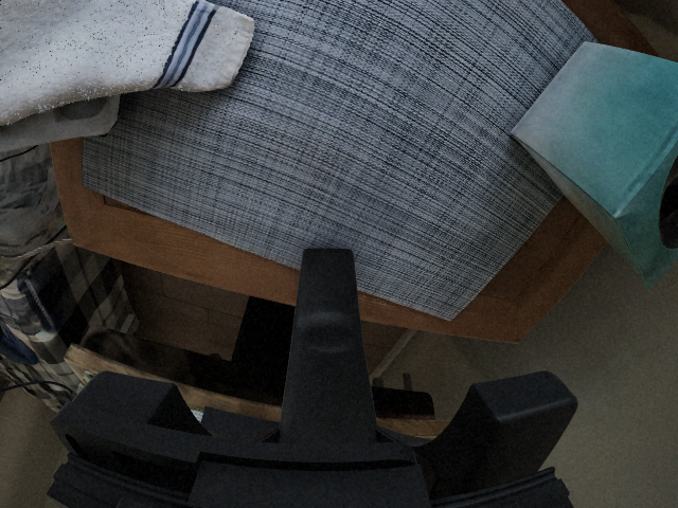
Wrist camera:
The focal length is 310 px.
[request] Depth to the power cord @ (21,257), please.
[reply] around 19.1 cm
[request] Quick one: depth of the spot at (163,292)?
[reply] around 124.2 cm
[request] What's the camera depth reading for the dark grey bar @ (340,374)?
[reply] around 15.5 cm
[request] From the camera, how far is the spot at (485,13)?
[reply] around 14.8 cm
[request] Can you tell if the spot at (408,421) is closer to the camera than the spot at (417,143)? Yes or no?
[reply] no
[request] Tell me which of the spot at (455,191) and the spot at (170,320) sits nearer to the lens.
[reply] the spot at (455,191)
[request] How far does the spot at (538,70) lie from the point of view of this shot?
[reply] around 16.9 cm
